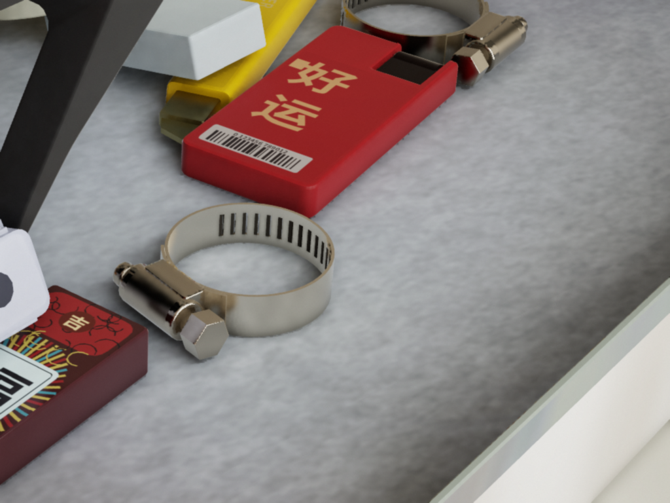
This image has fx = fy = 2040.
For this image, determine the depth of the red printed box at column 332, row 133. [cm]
44.9
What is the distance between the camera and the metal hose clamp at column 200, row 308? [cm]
39.4
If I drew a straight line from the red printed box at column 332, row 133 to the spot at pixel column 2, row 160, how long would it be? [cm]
9.6
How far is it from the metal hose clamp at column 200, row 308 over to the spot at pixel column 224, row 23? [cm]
9.1
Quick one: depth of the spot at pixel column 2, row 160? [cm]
37.4
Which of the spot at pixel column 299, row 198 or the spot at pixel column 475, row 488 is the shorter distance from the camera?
spot at pixel column 475, row 488
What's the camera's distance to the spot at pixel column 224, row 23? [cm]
45.9
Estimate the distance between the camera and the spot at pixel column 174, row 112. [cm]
45.7
